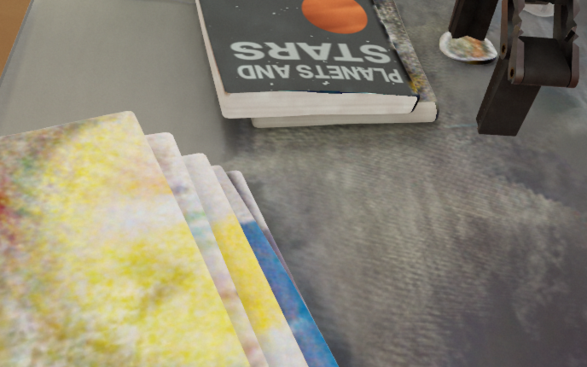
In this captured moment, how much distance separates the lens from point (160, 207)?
0.448 m

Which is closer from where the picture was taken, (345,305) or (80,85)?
(345,305)

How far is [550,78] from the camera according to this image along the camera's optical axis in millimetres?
395

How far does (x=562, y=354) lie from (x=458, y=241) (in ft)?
0.371

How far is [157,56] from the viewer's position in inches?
27.90

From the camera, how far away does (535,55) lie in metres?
0.401

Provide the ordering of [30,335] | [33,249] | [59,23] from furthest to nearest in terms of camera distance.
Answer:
1. [59,23]
2. [33,249]
3. [30,335]

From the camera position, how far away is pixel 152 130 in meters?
0.645

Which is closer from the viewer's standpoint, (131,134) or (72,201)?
(72,201)

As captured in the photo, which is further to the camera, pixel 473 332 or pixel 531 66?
pixel 473 332

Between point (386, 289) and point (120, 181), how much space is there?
21.9 centimetres

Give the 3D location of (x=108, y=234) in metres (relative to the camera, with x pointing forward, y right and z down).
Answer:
(0.429, -0.100, 0.028)

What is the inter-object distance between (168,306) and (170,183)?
0.348 feet

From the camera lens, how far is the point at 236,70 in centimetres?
63.1

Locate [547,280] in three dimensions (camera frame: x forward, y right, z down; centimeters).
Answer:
(60.3, 19.4, 7.4)

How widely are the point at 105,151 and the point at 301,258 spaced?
0.583ft

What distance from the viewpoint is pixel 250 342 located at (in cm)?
42.1

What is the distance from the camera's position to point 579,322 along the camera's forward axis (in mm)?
581

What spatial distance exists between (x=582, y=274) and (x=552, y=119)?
179 mm

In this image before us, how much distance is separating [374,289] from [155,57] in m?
0.296

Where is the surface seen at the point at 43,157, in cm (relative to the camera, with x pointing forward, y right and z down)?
(46.0, -14.5, -1.5)

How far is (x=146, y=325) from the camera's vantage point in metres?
0.395

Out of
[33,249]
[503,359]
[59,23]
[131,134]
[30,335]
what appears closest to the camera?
[30,335]
